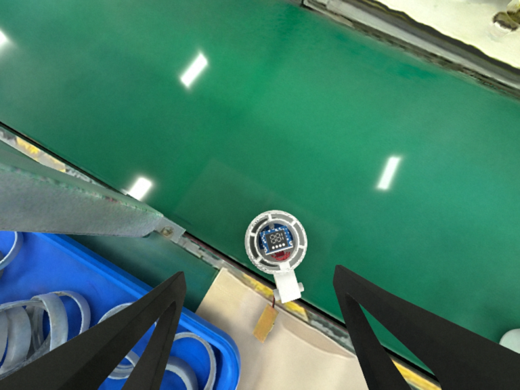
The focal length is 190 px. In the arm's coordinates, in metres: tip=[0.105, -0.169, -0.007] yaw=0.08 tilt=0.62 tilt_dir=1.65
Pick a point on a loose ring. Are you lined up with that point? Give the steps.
Loose ring: at (212, 356)
Going straight down, the gripper lands at: (257, 264)
Gap right in the image ≈ -0.040 m
Gap up in the image ≈ -0.079 m
Image right, in the arm's axes = (cos(yaw), sin(yaw)) = (cos(0.08), sin(0.08)) = (0.997, 0.080)
Image up, in the arm's axes = (-sin(yaw), cos(yaw)) = (-0.080, 0.997)
Move = gap right · image right + gap up · image up = -0.040 · (0.997, 0.080) + (-0.079) · (-0.080, 0.997) = (-0.034, -0.082) m
Target = tip + move = (0.105, -0.169) + (-0.034, -0.082) = (0.071, -0.251) m
Length of the move = √((-0.034)² + (-0.082)²) = 0.089 m
Lined up (within 0.02 m)? 0.089 ≥ 0.02, so no
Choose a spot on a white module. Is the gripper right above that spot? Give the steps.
White module: at (270, 235)
Going straight down, the gripper lands at: (257, 264)
Gap right in the image ≈ 0.011 m
Gap up in the image ≈ 0.026 m
Image right, in the arm's axes = (cos(yaw), sin(yaw)) = (cos(0.08), sin(0.08)) = (0.997, 0.080)
Image up, in the arm's axes = (-sin(yaw), cos(yaw)) = (-0.080, 0.997)
Move = gap right · image right + gap up · image up = 0.011 · (0.997, 0.080) + 0.026 · (-0.080, 0.997) = (0.009, 0.027) m
Target = tip + move = (0.105, -0.169) + (0.009, 0.027) = (0.114, -0.142) m
Length of the move = √(0.009² + 0.027²) = 0.028 m
Lined up (within 0.02 m)? 0.028 ≥ 0.02, so no
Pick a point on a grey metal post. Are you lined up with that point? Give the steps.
Grey metal post: at (63, 208)
Going straight down, the gripper lands at: (257, 264)
Gap right in the image ≈ -0.110 m
Gap up in the image ≈ 0.039 m
Image right, in the arm's axes = (cos(yaw), sin(yaw)) = (cos(0.08), sin(0.08)) = (0.997, 0.080)
Image up, in the arm's axes = (-sin(yaw), cos(yaw)) = (-0.080, 0.997)
Move = gap right · image right + gap up · image up = -0.110 · (0.997, 0.080) + 0.039 · (-0.080, 0.997) = (-0.113, 0.030) m
Target = tip + move = (0.105, -0.169) + (-0.113, 0.030) = (-0.008, -0.139) m
Length of the move = √((-0.113)² + 0.030²) = 0.117 m
Lined up (within 0.02 m)? 0.117 ≥ 0.02, so no
